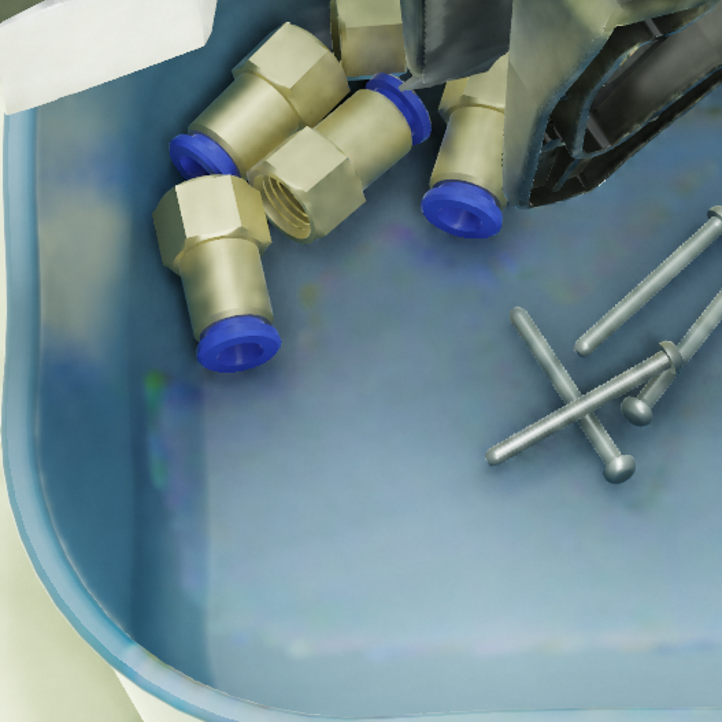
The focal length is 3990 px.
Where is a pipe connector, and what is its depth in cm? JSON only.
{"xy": [317, 165], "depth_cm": 59.8}
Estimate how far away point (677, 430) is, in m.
0.593
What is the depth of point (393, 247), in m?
0.608
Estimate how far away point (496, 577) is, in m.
0.580
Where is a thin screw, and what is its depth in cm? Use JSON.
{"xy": [711, 321], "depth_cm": 59.9}
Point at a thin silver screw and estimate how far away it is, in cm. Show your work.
Location: (674, 365)
Opposite edges: (494, 465), (679, 351)
Apparent span = sqrt((679 - 494)^2 + (465 - 351)^2) = 217 px
Actual span: about 3.2 cm
Distance = focal length * actual span / apparent span = 3990 * 3.2 / 217 = 58.8 cm
